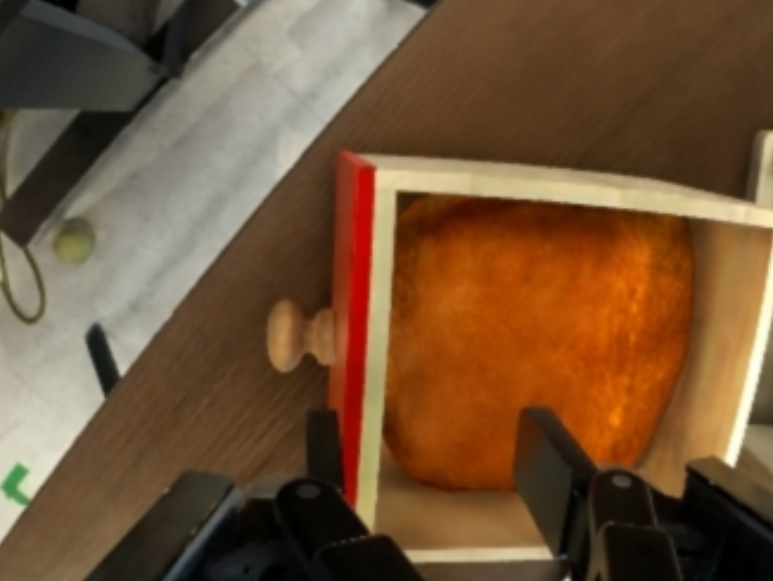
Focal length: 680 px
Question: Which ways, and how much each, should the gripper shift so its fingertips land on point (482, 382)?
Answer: Right by 0.9 inches, up by 0.0 inches and forward by 1.4 inches.

